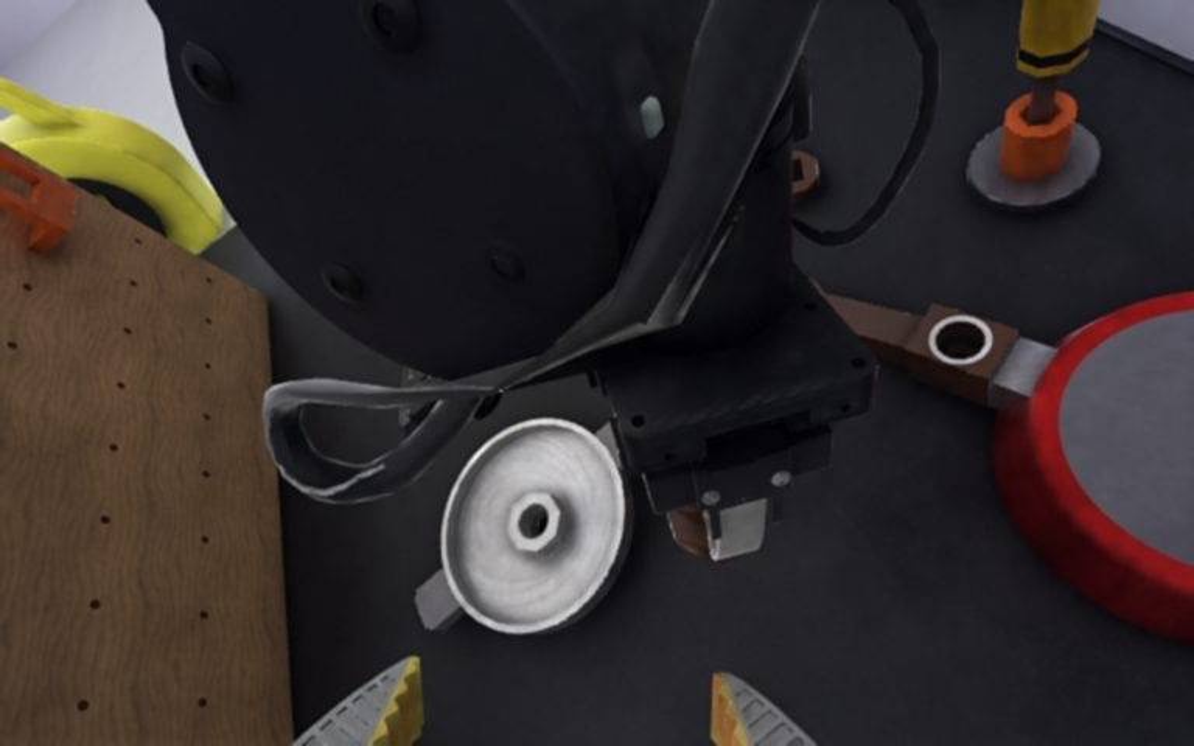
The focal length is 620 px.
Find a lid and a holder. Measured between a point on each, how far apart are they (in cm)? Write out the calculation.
Lid: at (562, 462), depth ≈ 35.9 cm
Holder: at (1001, 177), depth ≈ 31.9 cm
Offset across the image ≈ 27.4 cm
Depth offset = 35.9 − 31.9 = 4.0 cm
Total distance = √(offset across the image² + depth offset²) = √(27.4² + 4.0²) = 27.7 cm
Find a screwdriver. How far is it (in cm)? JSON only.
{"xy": [1048, 44], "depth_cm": 24.8}
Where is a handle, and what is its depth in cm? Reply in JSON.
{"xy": [925, 334], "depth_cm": 27.9}
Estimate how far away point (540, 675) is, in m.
0.329
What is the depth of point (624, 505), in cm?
31.5
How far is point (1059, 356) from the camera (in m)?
0.250
